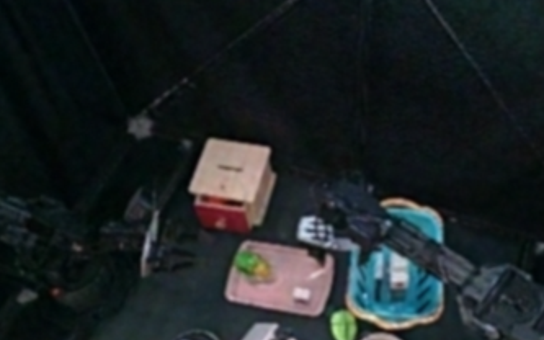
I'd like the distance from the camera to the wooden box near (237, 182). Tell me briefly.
1207 mm.
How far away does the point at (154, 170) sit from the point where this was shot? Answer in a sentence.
I'd say 1397 mm.
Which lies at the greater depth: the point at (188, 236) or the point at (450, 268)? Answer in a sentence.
The point at (188, 236) is further.
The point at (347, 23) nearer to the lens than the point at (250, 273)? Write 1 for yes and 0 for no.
1
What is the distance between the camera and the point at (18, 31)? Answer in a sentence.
It's roughly 1078 mm from the lens.
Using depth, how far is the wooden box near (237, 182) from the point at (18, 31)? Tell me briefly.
Looks like 483 mm.
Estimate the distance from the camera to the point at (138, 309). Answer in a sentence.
I'd say 1173 mm.
